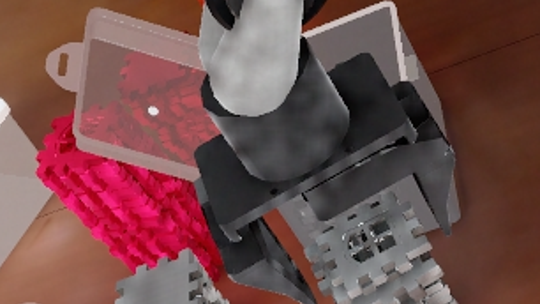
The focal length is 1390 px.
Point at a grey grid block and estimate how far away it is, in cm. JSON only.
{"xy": [337, 255], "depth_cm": 72.5}
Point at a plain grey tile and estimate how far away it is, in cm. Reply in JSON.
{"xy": [154, 297], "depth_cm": 77.2}
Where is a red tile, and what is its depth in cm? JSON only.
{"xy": [82, 161], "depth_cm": 82.4}
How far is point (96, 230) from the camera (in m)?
0.865
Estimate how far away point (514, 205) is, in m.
0.810
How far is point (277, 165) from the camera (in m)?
0.645
